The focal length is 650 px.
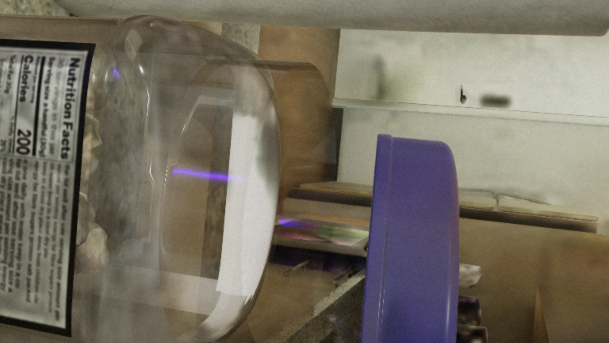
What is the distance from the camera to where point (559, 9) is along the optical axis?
28.1 cm

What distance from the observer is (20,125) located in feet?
0.69

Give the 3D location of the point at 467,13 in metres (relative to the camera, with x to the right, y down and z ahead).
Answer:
(0.074, -0.072, 0.296)

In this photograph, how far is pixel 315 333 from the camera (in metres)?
1.41

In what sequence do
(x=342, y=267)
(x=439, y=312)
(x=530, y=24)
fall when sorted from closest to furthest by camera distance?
(x=439, y=312), (x=530, y=24), (x=342, y=267)

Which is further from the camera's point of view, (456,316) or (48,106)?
(48,106)

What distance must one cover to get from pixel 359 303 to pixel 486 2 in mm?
1628

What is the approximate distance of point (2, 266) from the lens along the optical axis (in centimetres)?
21.3

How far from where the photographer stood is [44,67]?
20.7 centimetres

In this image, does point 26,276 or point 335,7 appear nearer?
point 26,276

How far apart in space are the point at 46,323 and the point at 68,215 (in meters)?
0.04

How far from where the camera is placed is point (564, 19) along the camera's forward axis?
0.29 metres

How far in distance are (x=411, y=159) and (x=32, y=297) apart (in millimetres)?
128

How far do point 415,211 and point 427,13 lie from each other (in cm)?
15.8

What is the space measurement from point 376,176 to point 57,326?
11.3cm

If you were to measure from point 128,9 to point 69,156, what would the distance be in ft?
0.56

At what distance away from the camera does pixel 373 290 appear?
0.16m

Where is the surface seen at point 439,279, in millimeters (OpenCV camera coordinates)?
(34, 27, 162)

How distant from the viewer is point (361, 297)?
186.4cm

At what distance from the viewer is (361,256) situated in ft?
6.72

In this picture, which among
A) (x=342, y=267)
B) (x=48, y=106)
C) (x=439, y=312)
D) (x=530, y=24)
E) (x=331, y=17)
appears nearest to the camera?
(x=439, y=312)

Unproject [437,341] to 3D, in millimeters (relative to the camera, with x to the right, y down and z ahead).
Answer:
(32, 41, 159)

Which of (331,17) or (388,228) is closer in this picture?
(388,228)
